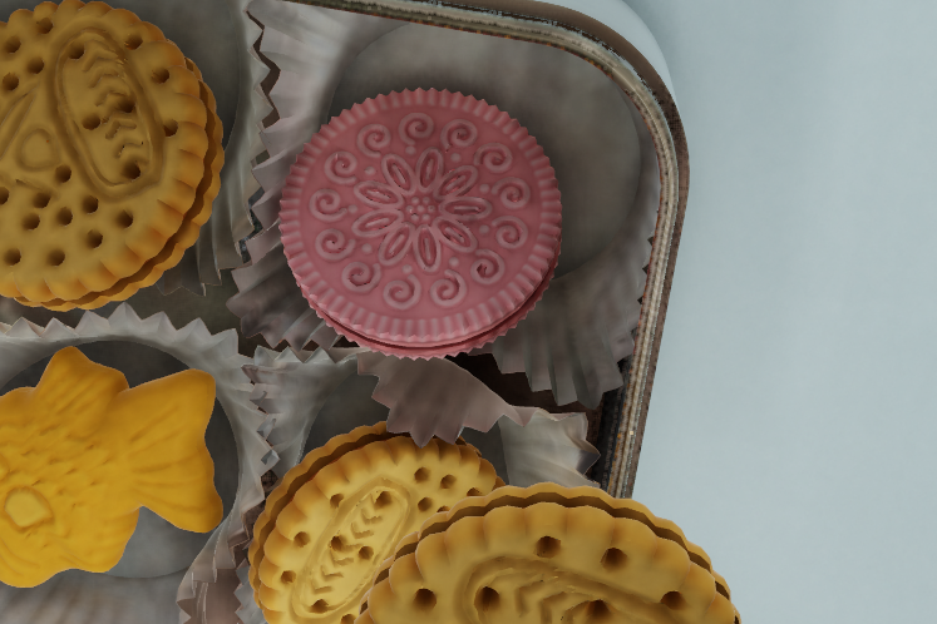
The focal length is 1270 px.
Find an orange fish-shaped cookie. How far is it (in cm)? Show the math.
Pixel: (16, 468)
Opposite edges: (72, 347), (86, 571)
Size in pixels = sqrt((86 - 72)**2 + (571 - 347)**2) = 224 px
Actual size ~ 4.1 cm
Depth = focal length * actual size / size in pixels = 1270 * 4.1 / 224 = 23.2 cm
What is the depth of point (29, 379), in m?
0.237
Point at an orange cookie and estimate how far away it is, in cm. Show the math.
Pixel: (85, 117)
Opposite edges: (84, 2), (84, 309)
Size in pixels = 309 - 2 = 307 px
Actual size ~ 4.7 cm
Depth = focal length * actual size / size in pixels = 1270 * 4.7 / 307 = 19.4 cm
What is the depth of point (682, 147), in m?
0.166
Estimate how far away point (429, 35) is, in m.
0.211
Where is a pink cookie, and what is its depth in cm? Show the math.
Pixel: (438, 206)
Opposite edges: (278, 224), (561, 224)
Size in pixels = 561 - 278 = 283 px
Actual size ~ 4.4 cm
Depth = focal length * actual size / size in pixels = 1270 * 4.4 / 283 = 19.7 cm
